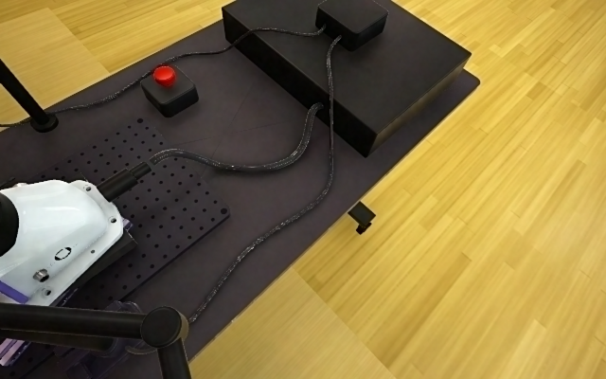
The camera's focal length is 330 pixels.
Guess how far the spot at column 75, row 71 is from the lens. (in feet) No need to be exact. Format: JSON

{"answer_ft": 6}

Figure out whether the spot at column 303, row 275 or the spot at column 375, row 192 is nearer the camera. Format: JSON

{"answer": "spot at column 303, row 275"}

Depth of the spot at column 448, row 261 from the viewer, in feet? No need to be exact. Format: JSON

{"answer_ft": 5}

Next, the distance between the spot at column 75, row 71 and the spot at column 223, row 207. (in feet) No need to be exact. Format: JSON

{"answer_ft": 6}

